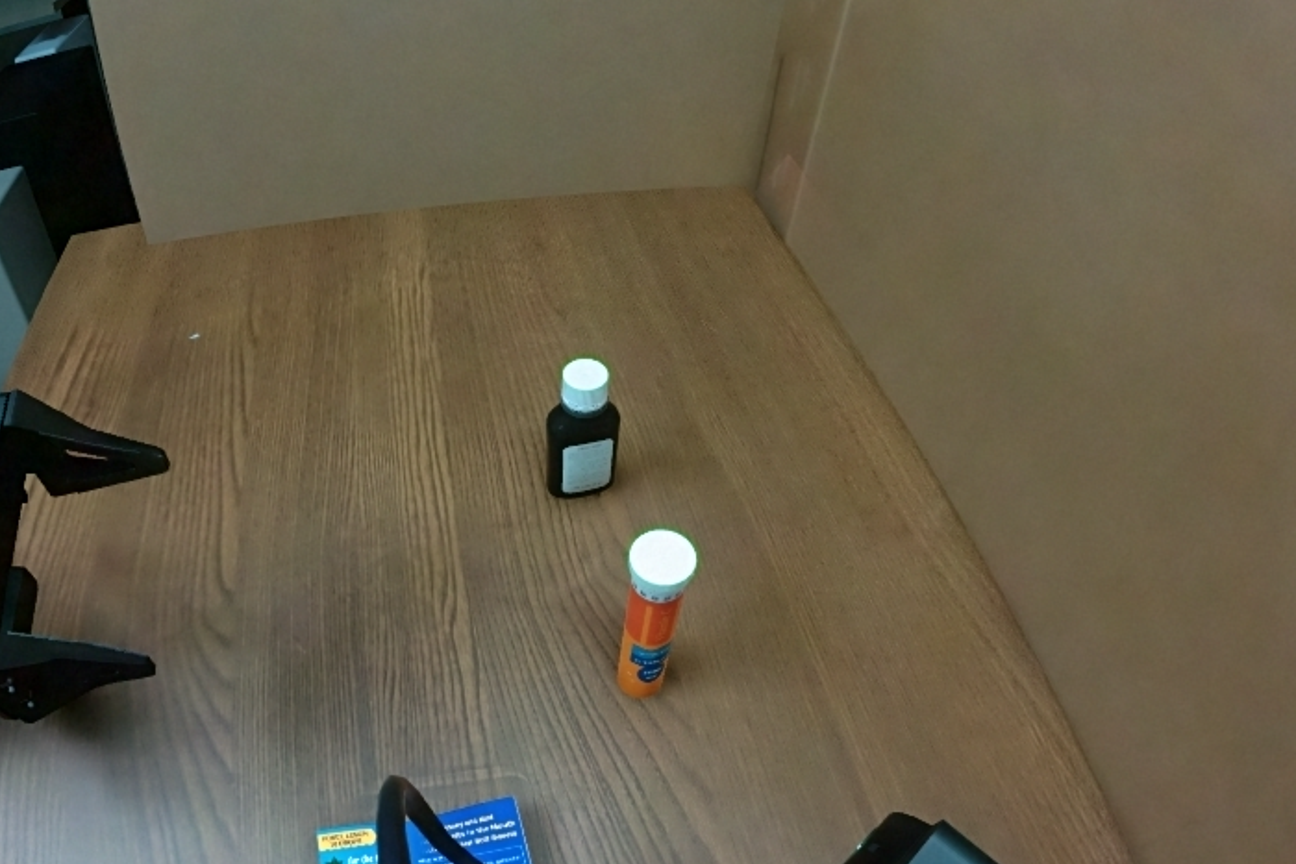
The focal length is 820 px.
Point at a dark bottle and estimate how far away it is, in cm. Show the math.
Location: (587, 437)
Edge pixels: (546, 445), (618, 445)
Apparent span = 618 - 546 = 72 px
Actual span ≈ 4.9 cm
Distance = focal length * actual span / apparent span = 820 * 4.9 / 72 = 55.8 cm
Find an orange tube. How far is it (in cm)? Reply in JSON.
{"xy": [645, 652], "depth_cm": 43.7}
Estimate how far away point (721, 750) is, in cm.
46.0
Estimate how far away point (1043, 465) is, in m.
0.505
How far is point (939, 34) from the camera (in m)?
0.558
